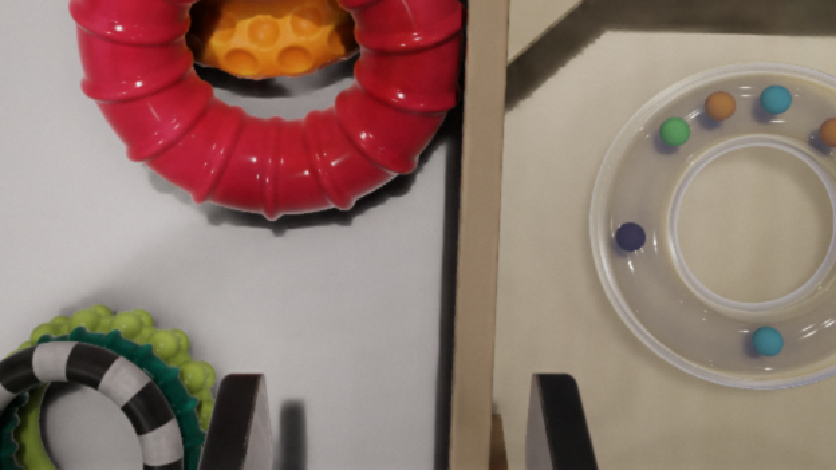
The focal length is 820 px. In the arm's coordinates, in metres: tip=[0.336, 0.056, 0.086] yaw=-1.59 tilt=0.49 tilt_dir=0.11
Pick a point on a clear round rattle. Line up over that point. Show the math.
Clear round rattle: at (634, 230)
Spot straight below the gripper: (422, 292)
Gap right in the picture ≈ 0.054 m
Gap up in the picture ≈ 0.022 m
Picture right, in the arm's axes = (cos(yaw), sin(yaw)) = (cos(-1.59), sin(-1.59)) = (-0.019, -1.000)
Picture up, in the arm's axes = (-sin(yaw), cos(yaw)) = (1.000, -0.019)
Move = gap right × picture right + gap up × picture up = 0.054 × (-0.019, -1.000) + 0.022 × (1.000, -0.019) = (0.021, -0.054) m
Target = tip + move = (0.336, 0.056) + (0.021, -0.054) = (0.357, 0.002) m
Length of the move = √(0.021² + (-0.054)²) = 0.058 m
Lined up to begin with (within 0.02 m)? 0.058 ≥ 0.02, so no
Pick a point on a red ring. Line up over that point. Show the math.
Red ring: at (166, 114)
Spot straight below the gripper: (422, 292)
Gap right in the picture ≈ -0.060 m
Gap up in the picture ≈ 0.051 m
Picture right, in the arm's axes = (cos(yaw), sin(yaw)) = (cos(-1.59), sin(-1.59)) = (-0.019, -1.000)
Picture up, in the arm's axes = (-sin(yaw), cos(yaw)) = (1.000, -0.019)
Move = gap right × picture right + gap up × picture up = -0.060 × (-0.019, -1.000) + 0.051 × (1.000, -0.019) = (0.052, 0.059) m
Target = tip + move = (0.336, 0.056) + (0.052, 0.059) = (0.388, 0.115) m
Length of the move = √(0.052² + 0.059²) = 0.079 m
Lined up to begin with (within 0.02 m)? 0.079 ≥ 0.02, so no
